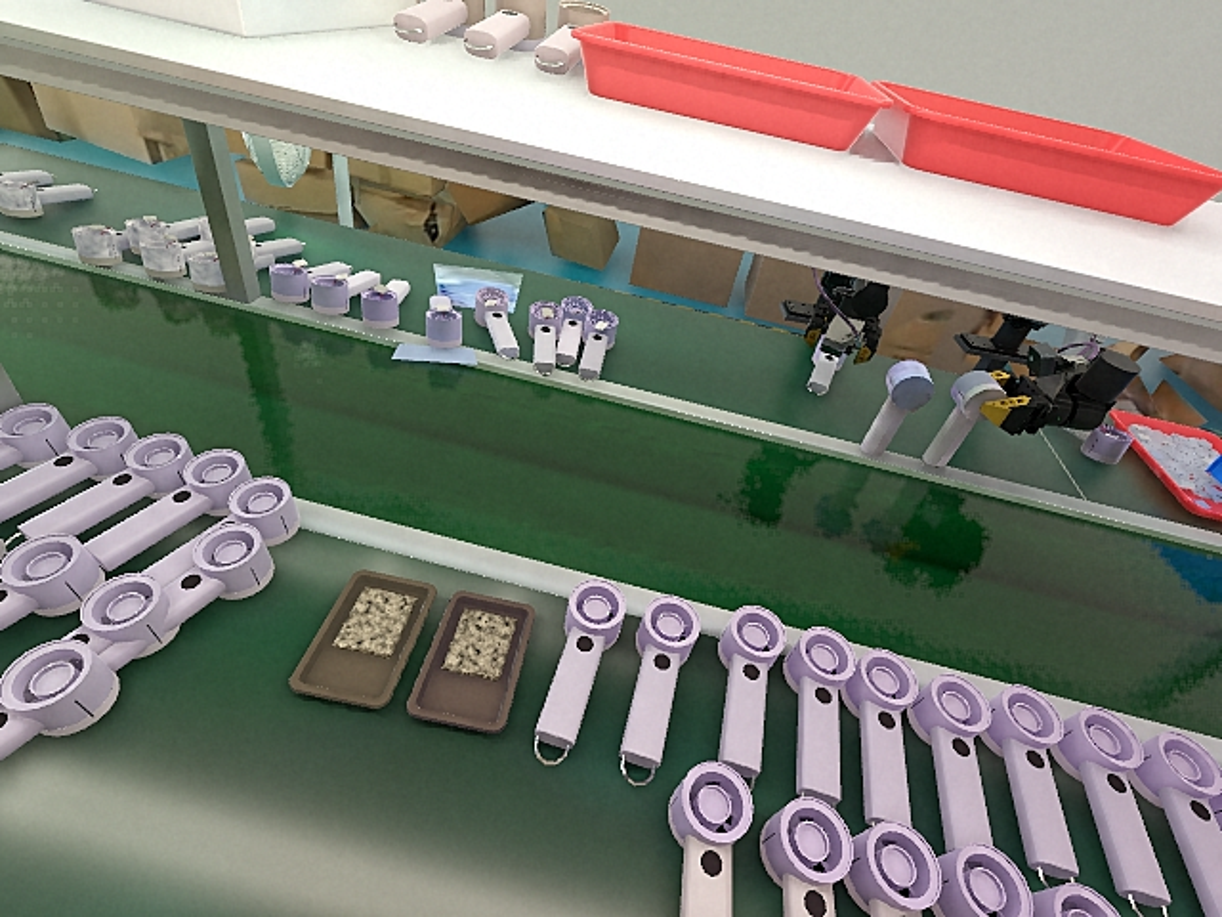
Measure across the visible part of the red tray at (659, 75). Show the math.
Actual size ≈ 27.8 cm
Edge pixels: (582, 54), (872, 118)
Size in the image = √((872 − 582)² + (118 − 54)²) = 297 px
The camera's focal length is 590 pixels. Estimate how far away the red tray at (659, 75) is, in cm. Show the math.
Depth = focal length × actual size / size in the image = 590 × 27.8 / 297 = 55.2 cm
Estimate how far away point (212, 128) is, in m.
0.915
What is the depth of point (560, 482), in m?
0.885
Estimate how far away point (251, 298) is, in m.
1.091
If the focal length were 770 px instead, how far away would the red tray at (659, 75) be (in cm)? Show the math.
Depth = focal length × actual size / size in the image = 770 × 27.8 / 297 = 72.1 cm
